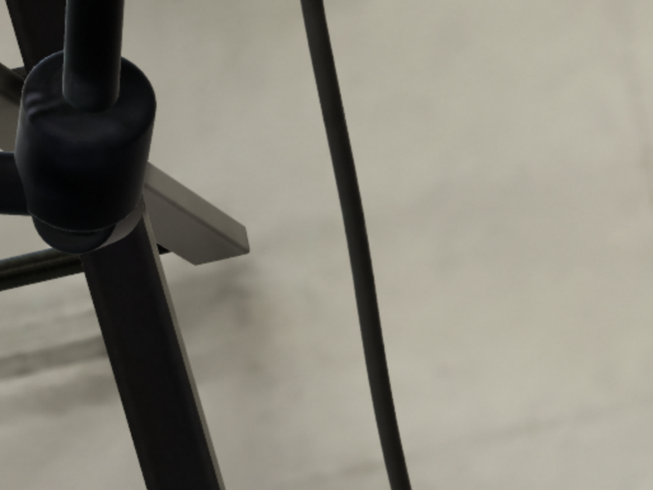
<question>How far away does the point at (280, 280) sit from the point where this was shot? No need to be exact. Answer in a sentence.</question>
<answer>It's about 2.3 m away.</answer>
<question>the depth at the point at (233, 393)? No need to be exact. Answer in a sentence.</question>
<answer>The point at (233, 393) sits about 2.3 m away.</answer>
<question>what depth is the point at (378, 292) at
No need to be exact. Tell me briefly.</question>
<answer>Somewhere near 2.3 m.</answer>
<question>How much distance separates the camera from the point at (429, 122)? No need to be exact. Tell me briefly.</question>
<answer>About 2.3 m.</answer>
